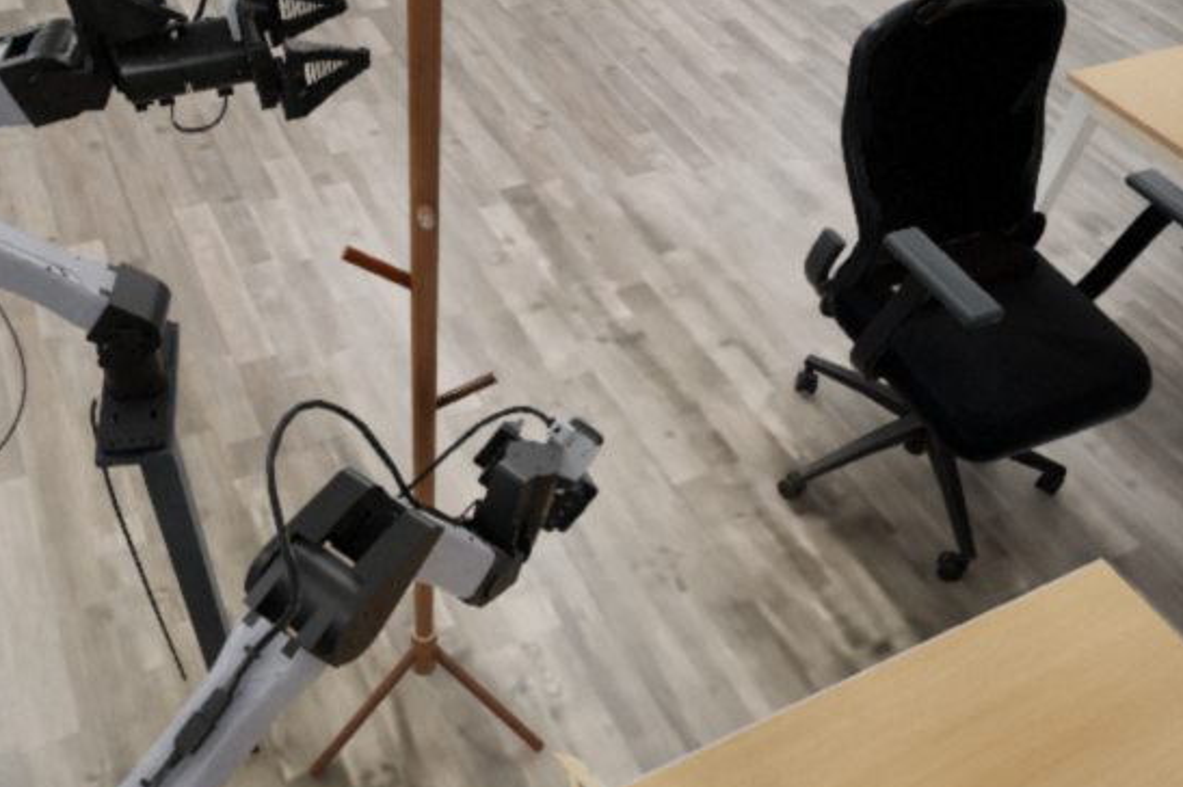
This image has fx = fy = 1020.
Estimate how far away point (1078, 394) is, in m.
1.972
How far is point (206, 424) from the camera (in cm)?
236.8
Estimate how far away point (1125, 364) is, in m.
2.028
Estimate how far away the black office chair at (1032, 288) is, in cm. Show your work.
Physical size ≈ 74.3 cm
Endpoints: (843, 164), (1150, 365)
Apparent size = √((1150 − 843)² + (365 − 164)²) = 367 px
Depth = focal length × physical size / apparent size = 1020 × 74.3 / 367 = 206.5 cm
